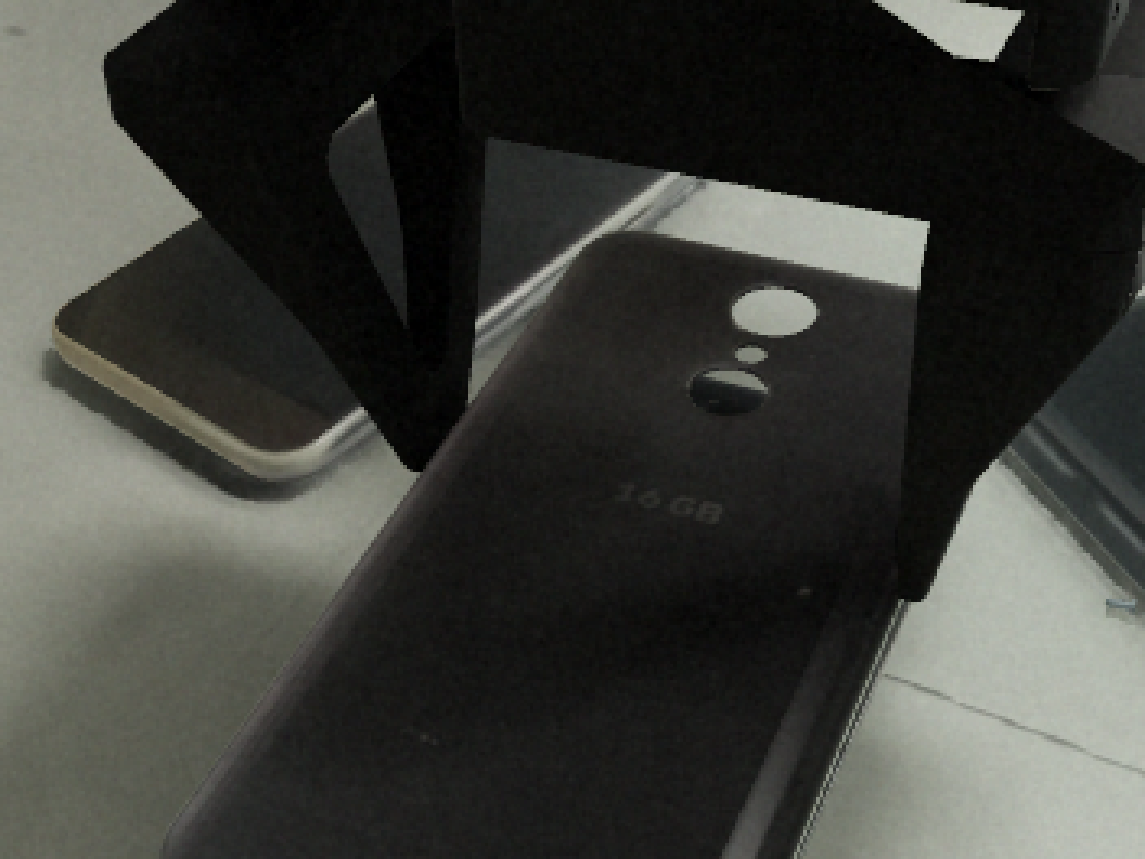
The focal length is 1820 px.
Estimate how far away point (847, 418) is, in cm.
26.3
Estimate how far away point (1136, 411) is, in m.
0.298
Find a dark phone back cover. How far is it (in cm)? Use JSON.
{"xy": [492, 746], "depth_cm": 22.4}
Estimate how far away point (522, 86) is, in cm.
18.3
